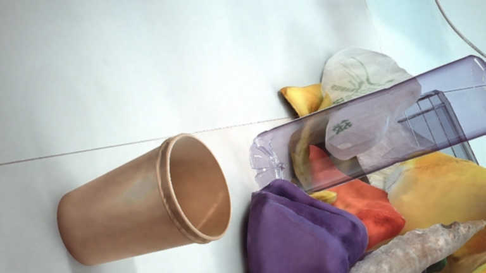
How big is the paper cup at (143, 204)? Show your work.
True size ≈ 11.6 cm
Edges: (59, 233), (225, 177)
Size in pixels = sqrt((225 - 59)^2 + (233 - 177)^2) = 175 px
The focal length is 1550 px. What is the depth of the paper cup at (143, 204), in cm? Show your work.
Distance = focal length * true size / size in pixels = 1550 * 11.6 / 175 = 102.7 cm
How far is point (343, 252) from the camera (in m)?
1.176
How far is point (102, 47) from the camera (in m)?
1.141
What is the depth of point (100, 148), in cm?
109.8
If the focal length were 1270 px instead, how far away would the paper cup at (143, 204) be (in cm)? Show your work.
Distance = focal length * true size / size in pixels = 1270 * 11.6 / 175 = 84.2 cm
